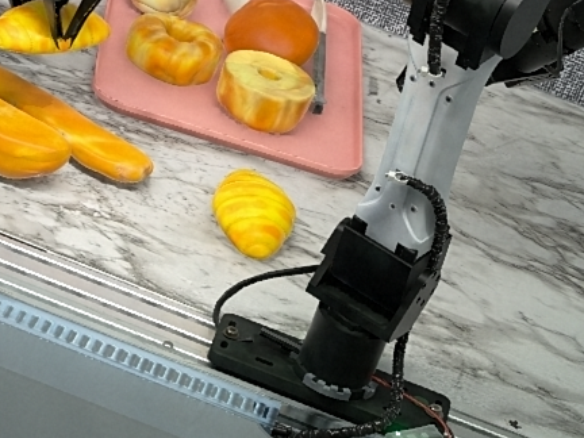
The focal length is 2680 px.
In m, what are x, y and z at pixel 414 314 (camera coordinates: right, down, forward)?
(0.097, 0.076, 2.142)

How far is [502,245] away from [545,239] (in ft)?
0.195

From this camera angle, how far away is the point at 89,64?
2559 mm

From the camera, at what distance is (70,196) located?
232.4 centimetres

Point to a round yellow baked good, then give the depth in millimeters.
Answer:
(264, 77), 2541 millimeters

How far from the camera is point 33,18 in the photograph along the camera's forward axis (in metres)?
2.294

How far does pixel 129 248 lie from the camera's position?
2281 mm

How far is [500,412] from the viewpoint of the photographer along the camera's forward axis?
225.3 cm

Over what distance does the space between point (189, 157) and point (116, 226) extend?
17.7 cm

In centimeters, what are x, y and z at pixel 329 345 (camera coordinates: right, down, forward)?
(2.9, 10.1, 214.0)

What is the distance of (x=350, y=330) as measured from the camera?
2.134m

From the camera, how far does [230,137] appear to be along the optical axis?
2.488m

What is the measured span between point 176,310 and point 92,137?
0.224m

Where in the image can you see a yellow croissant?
[16,27]

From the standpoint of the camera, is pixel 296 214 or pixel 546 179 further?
pixel 546 179

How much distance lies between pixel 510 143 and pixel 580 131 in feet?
0.378

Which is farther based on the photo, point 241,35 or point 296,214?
point 241,35

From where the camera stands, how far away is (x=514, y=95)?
282.4 centimetres
